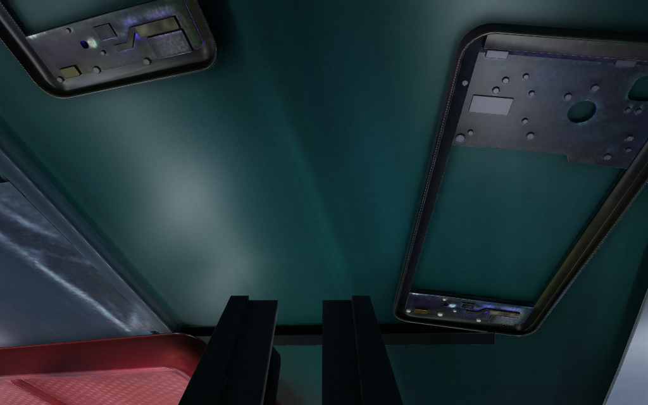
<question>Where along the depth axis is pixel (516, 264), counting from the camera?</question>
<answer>Approx. 8.4 in</answer>
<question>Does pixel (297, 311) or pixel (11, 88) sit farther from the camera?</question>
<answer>Pixel (297, 311)</answer>
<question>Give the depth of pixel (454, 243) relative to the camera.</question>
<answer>Approx. 8.2 in</answer>
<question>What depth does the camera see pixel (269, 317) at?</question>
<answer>Approx. 4.1 in</answer>
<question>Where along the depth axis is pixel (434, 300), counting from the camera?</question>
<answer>Approx. 9.4 in</answer>
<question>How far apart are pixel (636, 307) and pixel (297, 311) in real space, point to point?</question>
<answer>Approx. 7.4 in</answer>
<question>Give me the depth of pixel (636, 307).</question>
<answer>Approx. 8.9 in</answer>
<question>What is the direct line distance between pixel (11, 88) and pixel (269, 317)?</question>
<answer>Approx. 6.3 in</answer>
